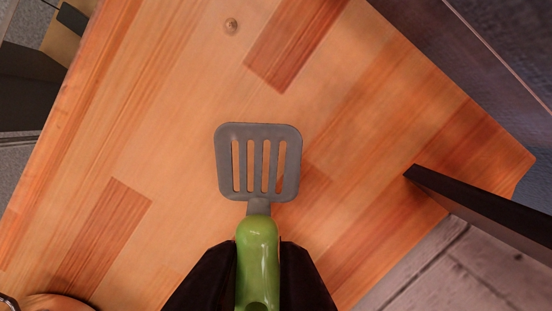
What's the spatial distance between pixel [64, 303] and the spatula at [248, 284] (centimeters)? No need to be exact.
Roughly 16 cm.
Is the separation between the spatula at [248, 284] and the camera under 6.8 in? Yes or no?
Yes
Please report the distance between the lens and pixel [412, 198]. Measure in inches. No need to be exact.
The depth is 5 in.
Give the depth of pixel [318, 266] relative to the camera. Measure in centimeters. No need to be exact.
It's 13 cm away.
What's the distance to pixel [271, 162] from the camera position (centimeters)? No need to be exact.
That's 7 cm.
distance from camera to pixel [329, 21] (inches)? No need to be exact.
The depth is 4 in.
